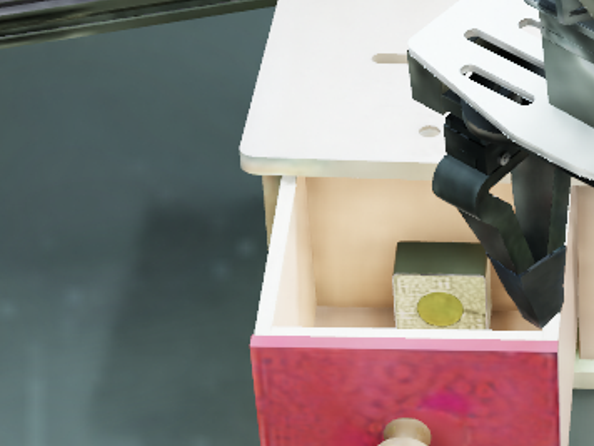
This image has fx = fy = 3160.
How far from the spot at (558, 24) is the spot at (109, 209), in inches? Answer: Approximately 16.9in.
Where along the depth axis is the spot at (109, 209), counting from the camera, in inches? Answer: Approximately 55.3in.
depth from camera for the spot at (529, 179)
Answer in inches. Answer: Approximately 44.0in.
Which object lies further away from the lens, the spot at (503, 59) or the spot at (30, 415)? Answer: The spot at (30, 415).
